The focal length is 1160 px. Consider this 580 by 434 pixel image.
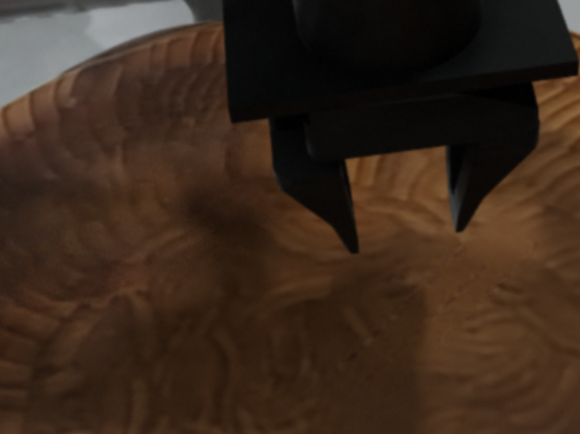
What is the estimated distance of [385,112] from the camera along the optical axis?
1.128ft

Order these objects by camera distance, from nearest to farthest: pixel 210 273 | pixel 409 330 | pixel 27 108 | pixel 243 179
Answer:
pixel 409 330 → pixel 210 273 → pixel 243 179 → pixel 27 108

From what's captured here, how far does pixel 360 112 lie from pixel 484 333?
13.6cm

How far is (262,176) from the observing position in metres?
0.511

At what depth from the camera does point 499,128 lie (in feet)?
1.151

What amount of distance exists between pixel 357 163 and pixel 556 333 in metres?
0.122

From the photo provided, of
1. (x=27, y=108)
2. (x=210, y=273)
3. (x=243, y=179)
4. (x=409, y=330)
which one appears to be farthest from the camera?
(x=27, y=108)

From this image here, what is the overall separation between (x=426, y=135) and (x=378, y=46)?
0.037 meters

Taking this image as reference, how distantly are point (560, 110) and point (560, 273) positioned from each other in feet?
0.307

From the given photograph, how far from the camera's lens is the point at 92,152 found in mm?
534

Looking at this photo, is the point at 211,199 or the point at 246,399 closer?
the point at 246,399

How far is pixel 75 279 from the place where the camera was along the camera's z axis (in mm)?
484

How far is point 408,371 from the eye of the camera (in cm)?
43.4

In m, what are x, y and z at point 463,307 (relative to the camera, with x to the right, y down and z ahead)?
(0.068, 0.036, 0.451)

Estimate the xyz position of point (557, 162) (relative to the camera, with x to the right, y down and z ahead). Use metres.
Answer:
(0.115, -0.024, 0.495)

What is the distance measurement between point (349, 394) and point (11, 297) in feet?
0.489

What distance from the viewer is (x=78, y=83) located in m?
0.569

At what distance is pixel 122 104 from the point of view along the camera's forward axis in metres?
0.554

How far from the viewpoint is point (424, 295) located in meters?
0.457

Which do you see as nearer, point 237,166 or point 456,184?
point 456,184

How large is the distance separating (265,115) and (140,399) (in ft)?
0.491

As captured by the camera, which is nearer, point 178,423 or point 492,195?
point 178,423

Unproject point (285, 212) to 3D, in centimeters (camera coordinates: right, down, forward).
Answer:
(-0.2, -0.2, 49.5)
